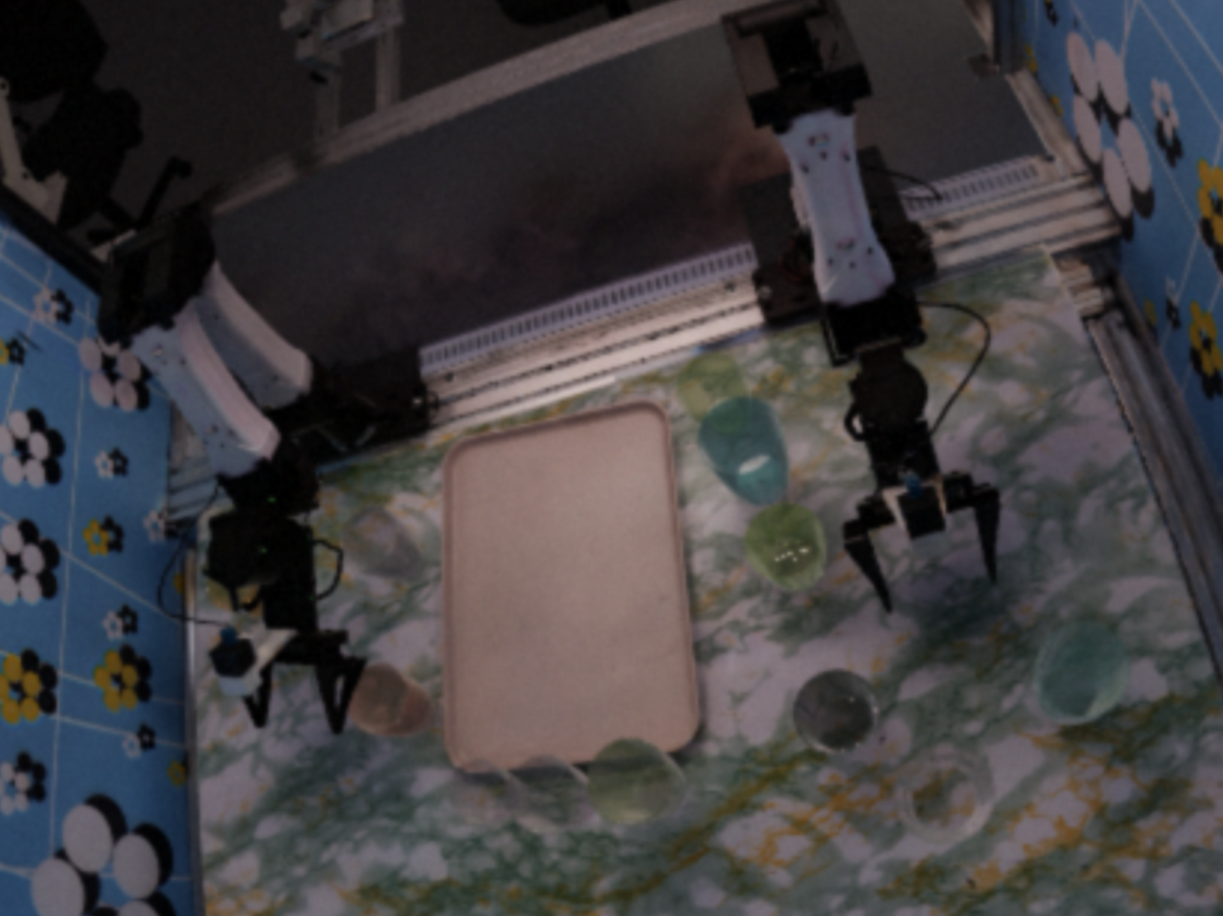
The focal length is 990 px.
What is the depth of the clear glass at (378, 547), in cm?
108.5
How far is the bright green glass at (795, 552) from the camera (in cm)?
91.2
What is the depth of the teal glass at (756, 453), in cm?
97.1
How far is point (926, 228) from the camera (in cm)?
107.1
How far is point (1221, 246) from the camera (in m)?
0.738
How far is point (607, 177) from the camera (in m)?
1.239
